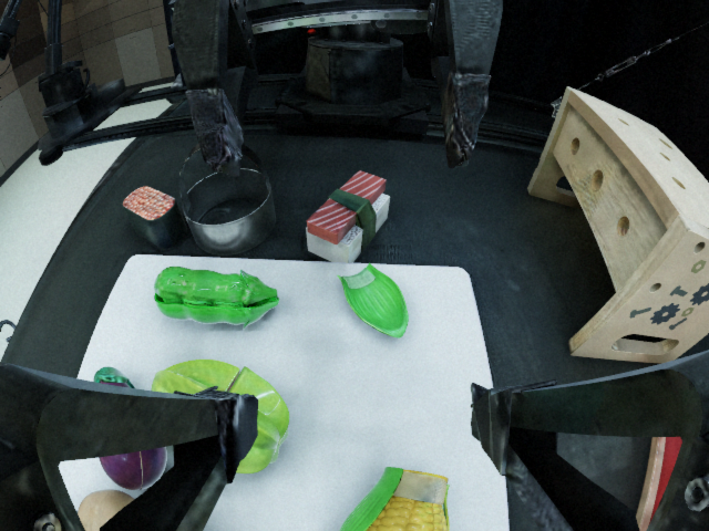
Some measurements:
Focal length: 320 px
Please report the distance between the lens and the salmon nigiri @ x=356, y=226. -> 227mm
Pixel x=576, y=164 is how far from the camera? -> 221mm
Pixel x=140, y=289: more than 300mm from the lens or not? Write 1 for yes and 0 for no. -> 0
